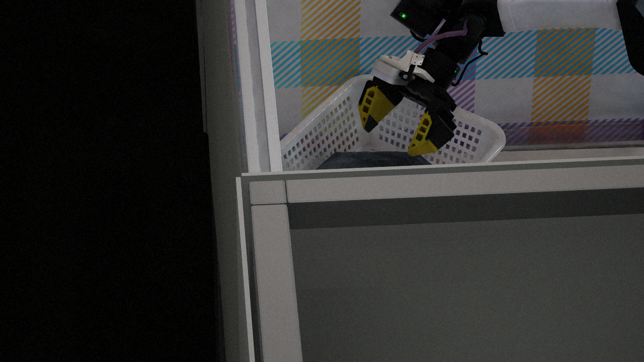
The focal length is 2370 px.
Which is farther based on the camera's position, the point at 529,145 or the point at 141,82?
the point at 141,82

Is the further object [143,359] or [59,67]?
[59,67]

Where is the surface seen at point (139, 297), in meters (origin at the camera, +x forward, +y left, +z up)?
(4.395, 0.338, -0.216)

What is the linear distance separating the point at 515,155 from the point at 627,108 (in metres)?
0.204

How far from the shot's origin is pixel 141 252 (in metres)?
4.489

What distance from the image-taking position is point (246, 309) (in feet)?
5.986

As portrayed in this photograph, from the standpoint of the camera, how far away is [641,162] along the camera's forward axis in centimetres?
196.9

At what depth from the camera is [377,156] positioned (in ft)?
11.199

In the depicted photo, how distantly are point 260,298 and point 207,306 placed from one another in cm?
255.3

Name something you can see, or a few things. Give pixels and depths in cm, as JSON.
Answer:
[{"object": "white plastic basket", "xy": [325, 108], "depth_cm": 344.2}]

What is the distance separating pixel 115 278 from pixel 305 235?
2472 mm

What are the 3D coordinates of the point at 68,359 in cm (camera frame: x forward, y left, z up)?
(426.9, 45.5, -32.2)

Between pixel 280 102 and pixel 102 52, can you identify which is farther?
pixel 102 52

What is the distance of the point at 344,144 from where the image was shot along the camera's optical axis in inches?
137.72

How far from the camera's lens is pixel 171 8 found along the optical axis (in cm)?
508.0

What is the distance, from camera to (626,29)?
318.8 cm

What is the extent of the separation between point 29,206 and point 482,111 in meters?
1.294

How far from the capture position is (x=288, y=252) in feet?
6.150
